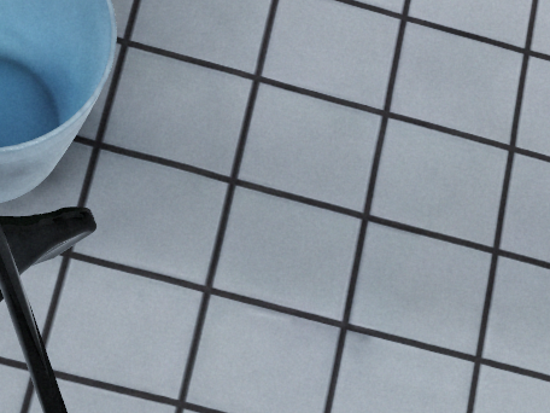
What distance separates point <91, 301> from the camera (centimeters)? Tell me briefly.
48.0cm from the camera.
What is the Euclidean distance between point <128, 186> and point <195, 217> (centimeters)? Tell me briefly.
Around 2.5cm, point to point.
Report the depth value at point <454, 273>. (in centimeters) Tell me briefly.
Roughly 50.7cm from the viewpoint.
Please report the distance between the lens and point <185, 396>. (in centimeters) Answer in a sentence.
It's roughly 47.6cm from the lens.
please estimate depth for point <421, 409>
(in centimeters) Tell me briefly.
Maybe 49.1cm.
